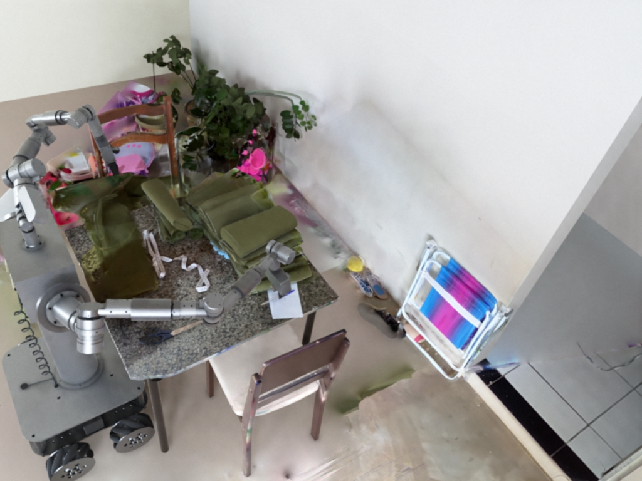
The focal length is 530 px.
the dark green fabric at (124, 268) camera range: 7.1 ft
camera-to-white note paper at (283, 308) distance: 7.0 ft
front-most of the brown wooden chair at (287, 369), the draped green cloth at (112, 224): the brown wooden chair
